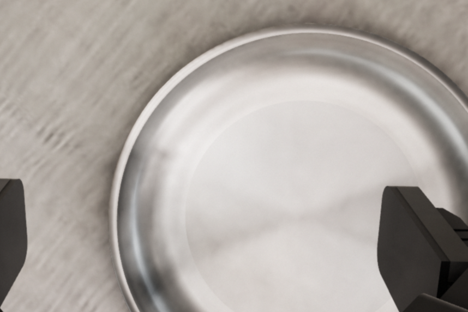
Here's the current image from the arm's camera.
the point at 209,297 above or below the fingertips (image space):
below
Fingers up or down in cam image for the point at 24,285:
down
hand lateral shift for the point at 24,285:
left 0.067 metres
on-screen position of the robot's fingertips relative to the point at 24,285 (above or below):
above
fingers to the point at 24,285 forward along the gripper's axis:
0.066 metres
